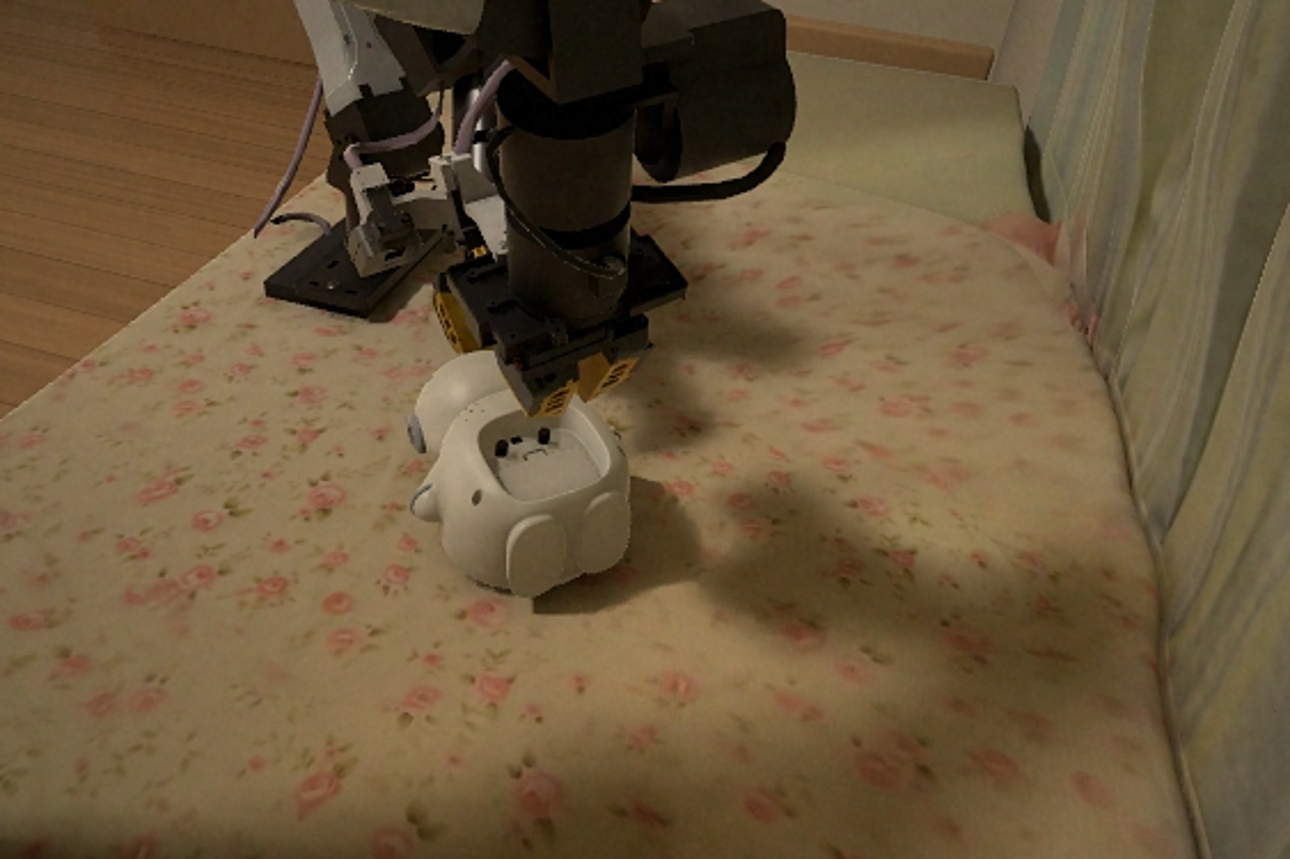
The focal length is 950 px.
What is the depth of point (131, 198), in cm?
201.2
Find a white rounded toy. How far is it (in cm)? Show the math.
Location: (459, 397)
Opposite edges: (408, 423), (627, 542)
Span in the image = √((627 - 408)² + (542 - 423)²) = 249 px
Physical span ≈ 16.6 cm
Distance from the camera = focal length · physical span / span in the image = 950 · 16.6 / 249 = 63.3 cm
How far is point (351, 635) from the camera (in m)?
0.551
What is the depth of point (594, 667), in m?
0.544
